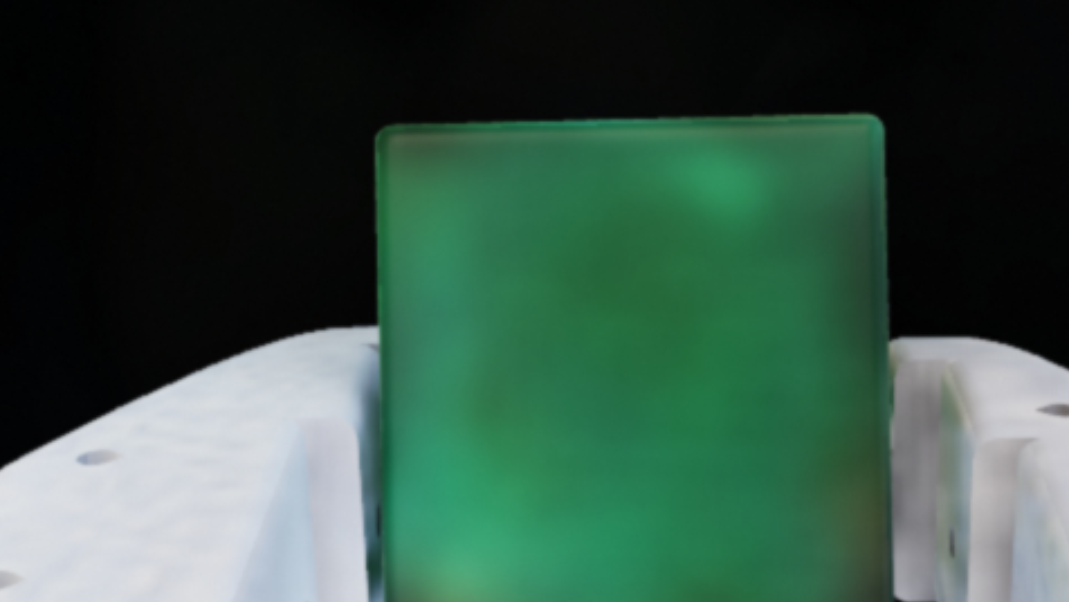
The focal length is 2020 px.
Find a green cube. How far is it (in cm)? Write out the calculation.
Location: (537, 347)
Endpoints: (380, 380), (889, 371)
Apparent size = sqrt((889 - 380)**2 + (380 - 371)**2) = 509 px
Physical size ~ 2.0 cm
Distance = focal length * physical size / apparent size = 2020 * 2.0 / 509 = 7.9 cm
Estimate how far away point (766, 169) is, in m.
0.079
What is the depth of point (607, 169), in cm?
7.9
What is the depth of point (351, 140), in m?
0.150
